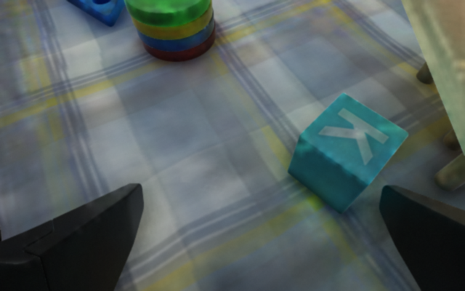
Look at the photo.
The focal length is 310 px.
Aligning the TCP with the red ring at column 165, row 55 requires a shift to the left.
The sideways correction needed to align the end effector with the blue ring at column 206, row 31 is 2.5 cm left.
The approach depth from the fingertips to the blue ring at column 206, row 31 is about 7.9 cm.
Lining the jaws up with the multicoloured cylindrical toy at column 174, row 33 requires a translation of 4.0 cm left and 5.6 cm up.
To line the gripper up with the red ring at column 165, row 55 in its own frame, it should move 4.8 cm left and 4.5 cm up.
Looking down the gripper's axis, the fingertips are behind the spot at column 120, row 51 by 8.6 cm.
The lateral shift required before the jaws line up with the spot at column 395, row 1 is 9.7 cm right.
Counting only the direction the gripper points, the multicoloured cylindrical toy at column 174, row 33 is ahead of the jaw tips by 6.6 cm.
